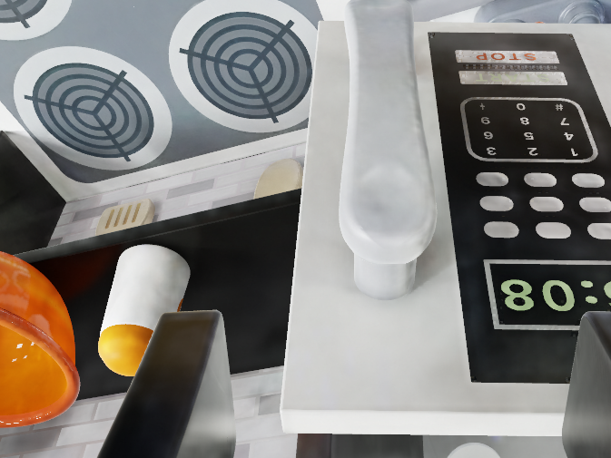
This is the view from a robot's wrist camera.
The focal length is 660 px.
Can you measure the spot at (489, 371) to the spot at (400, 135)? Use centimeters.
Around 5.2 cm
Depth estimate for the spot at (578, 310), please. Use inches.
Around 5.4 in
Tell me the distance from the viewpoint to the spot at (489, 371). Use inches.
Around 5.0 in
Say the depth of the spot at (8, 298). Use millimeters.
Around 290 mm
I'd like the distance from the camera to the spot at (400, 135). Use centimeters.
Around 13.7 cm
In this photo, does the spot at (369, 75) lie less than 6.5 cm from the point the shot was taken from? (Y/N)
N
